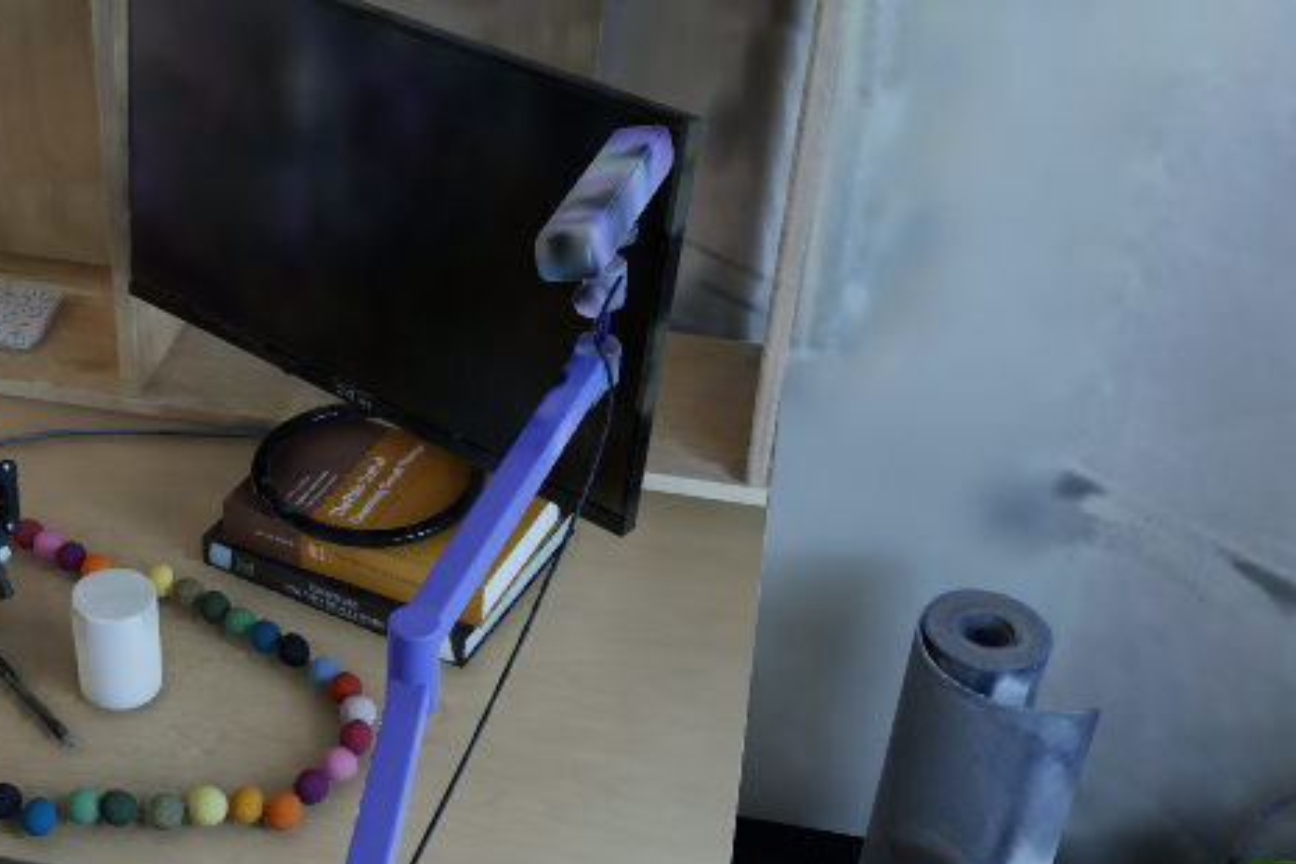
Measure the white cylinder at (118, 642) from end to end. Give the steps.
Actual size ≈ 10.9 cm
Edges: (109, 569), (126, 707)
Size in the image = √((126 − 109)² + (707 − 569)²) = 139 px
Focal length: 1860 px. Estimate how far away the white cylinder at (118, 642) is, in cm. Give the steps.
Depth = focal length × actual size / size in the image = 1860 × 10.9 / 139 = 145.9 cm
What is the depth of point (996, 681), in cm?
175.2
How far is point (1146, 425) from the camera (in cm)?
186.0
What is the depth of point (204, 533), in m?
1.581
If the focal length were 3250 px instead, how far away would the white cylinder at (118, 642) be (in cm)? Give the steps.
Depth = focal length × actual size / size in the image = 3250 × 10.9 / 139 = 254.9 cm
